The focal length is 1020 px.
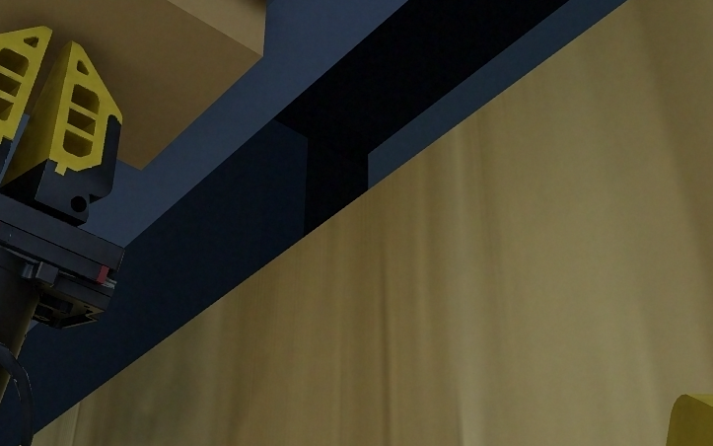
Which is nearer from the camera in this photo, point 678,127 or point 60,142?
point 678,127

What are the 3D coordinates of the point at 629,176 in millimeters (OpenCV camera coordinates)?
(76, -13, 286)

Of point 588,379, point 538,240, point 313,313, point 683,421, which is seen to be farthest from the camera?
point 313,313

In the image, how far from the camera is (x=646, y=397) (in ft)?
0.83

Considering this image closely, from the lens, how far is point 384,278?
359 mm

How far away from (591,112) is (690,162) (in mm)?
45

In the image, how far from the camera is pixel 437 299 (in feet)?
1.09

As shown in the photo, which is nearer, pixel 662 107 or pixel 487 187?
pixel 662 107

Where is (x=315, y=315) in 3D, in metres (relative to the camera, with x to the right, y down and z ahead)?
(-0.016, 0.035, 0.385)

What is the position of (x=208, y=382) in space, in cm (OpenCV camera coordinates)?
(-6.3, 6.7, 43.0)

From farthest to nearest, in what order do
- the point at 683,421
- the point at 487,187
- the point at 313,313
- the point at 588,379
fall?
the point at 313,313, the point at 487,187, the point at 588,379, the point at 683,421

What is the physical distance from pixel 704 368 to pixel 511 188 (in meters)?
0.10

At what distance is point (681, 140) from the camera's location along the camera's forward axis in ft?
0.91

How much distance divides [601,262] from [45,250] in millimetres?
182

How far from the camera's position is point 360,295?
36.7cm

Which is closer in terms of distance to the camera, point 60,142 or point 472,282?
point 472,282

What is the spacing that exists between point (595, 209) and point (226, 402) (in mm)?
186

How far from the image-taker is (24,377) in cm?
32.5

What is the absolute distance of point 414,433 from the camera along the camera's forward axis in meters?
0.31

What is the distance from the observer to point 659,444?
0.24m

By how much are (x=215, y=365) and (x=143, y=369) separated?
0.231ft

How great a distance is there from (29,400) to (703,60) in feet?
0.76

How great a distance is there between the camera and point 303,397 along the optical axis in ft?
1.21
